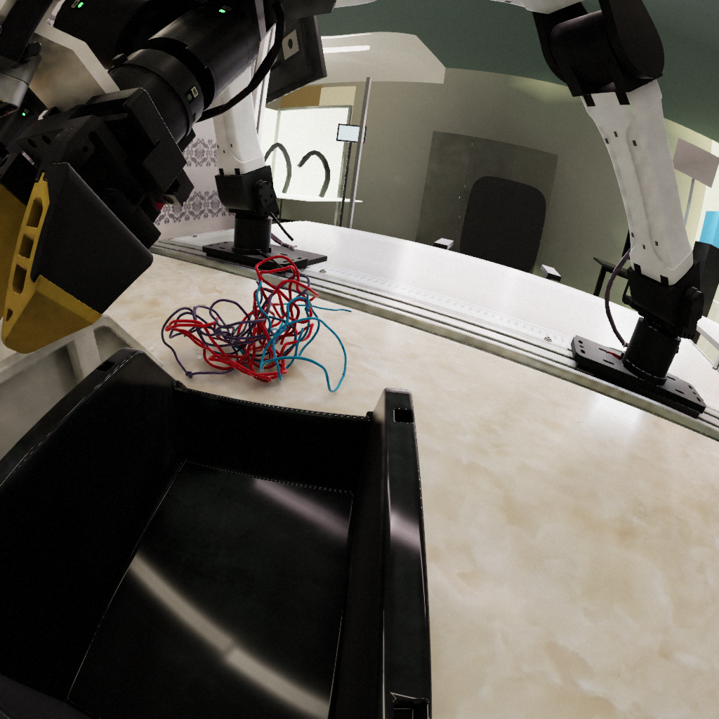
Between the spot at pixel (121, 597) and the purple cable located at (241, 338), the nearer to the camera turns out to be the spot at pixel (121, 597).
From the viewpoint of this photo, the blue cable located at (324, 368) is 9.1 inches away.
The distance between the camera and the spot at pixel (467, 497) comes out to 7.3 inches.
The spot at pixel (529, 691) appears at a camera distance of 3.4 inches.
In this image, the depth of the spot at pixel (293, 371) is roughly 11.1 inches.
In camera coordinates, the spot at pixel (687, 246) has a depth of 9.3 inches.
